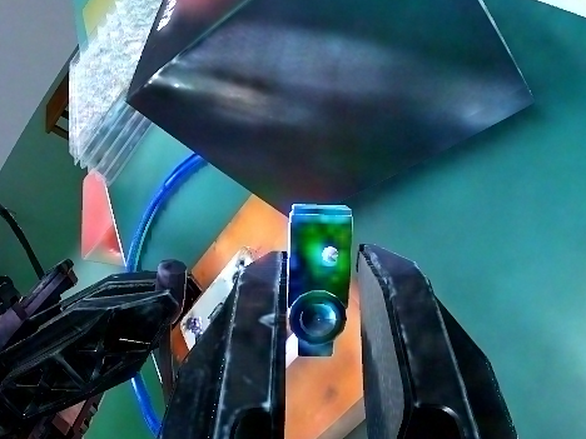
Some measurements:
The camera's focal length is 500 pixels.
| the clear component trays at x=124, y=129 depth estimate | 0.501 m |
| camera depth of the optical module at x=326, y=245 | 0.101 m |
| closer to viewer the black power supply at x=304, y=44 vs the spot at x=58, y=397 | The spot at x=58, y=397 |
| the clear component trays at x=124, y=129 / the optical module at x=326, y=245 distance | 0.452 m |
